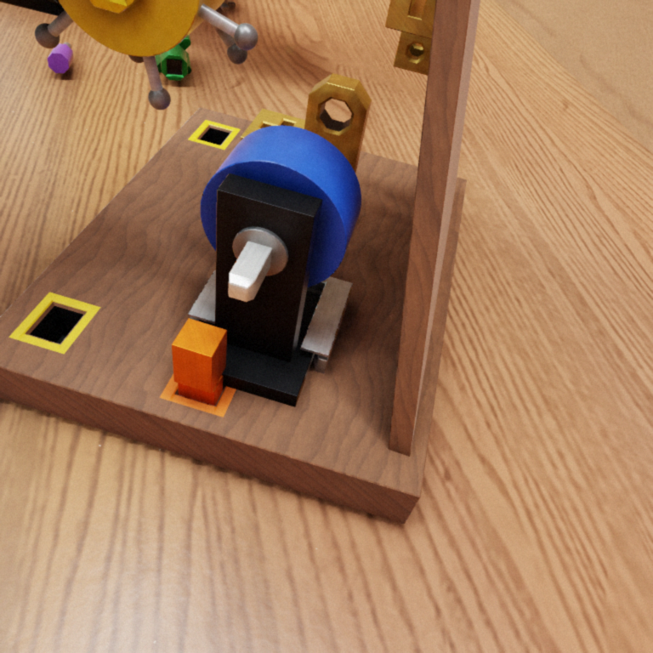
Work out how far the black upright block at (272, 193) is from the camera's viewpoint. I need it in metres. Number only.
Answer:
0.168
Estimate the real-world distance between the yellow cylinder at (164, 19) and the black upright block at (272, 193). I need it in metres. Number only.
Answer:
0.056
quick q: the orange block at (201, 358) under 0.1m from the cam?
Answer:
nope
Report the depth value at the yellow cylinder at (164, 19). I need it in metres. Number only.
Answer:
0.160
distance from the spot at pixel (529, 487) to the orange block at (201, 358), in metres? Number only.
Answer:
0.141
